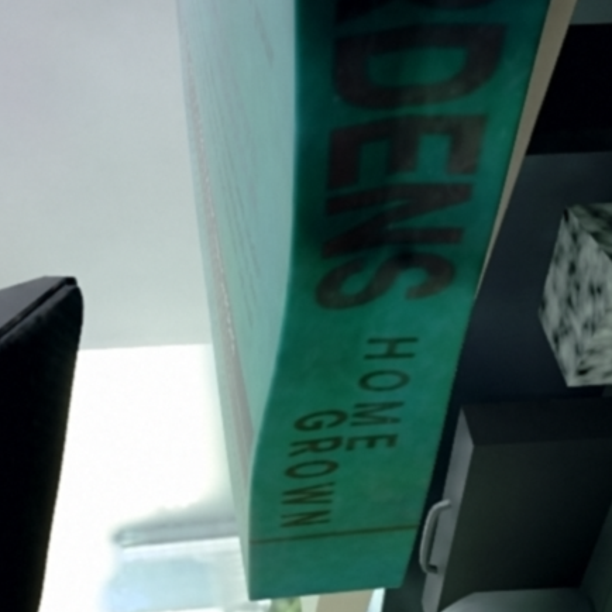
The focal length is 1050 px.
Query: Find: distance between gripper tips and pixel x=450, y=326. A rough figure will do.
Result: 5 cm
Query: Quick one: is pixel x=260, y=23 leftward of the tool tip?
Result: Yes
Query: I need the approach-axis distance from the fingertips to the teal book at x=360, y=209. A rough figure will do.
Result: 2 cm
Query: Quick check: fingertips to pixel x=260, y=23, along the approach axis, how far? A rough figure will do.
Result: 3 cm
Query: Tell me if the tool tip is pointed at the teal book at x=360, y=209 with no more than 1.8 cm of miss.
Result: Yes
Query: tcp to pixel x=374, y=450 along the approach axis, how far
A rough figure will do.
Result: 4 cm
